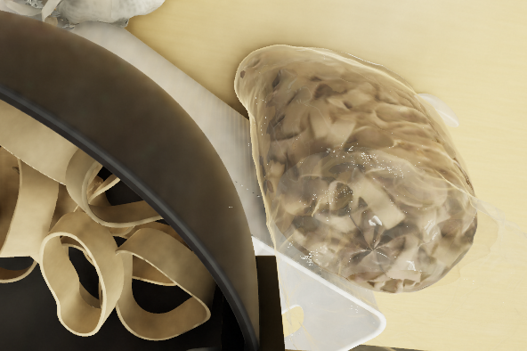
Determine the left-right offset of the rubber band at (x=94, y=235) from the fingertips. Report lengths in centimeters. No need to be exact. Left 5 centimeters
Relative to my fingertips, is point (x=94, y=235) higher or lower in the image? Higher
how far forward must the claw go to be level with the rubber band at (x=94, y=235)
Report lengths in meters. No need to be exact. 0.02 meters
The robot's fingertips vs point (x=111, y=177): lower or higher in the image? Lower
